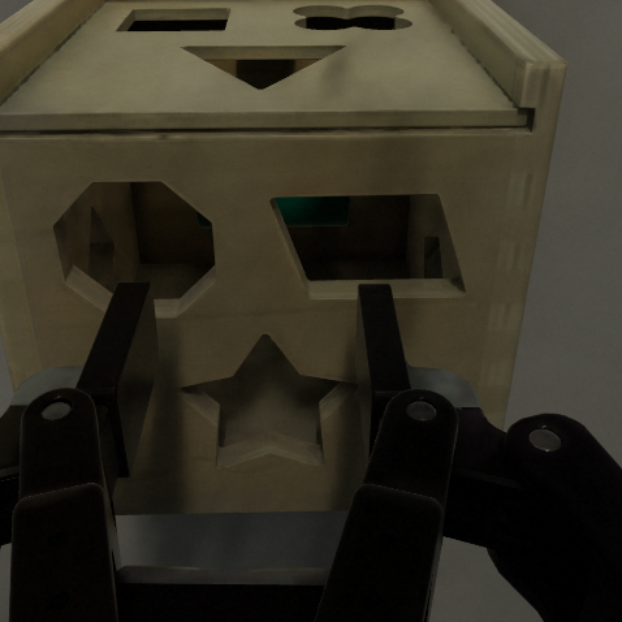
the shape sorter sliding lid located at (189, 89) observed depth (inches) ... 7.2
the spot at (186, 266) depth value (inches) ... 13.3
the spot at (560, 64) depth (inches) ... 6.5
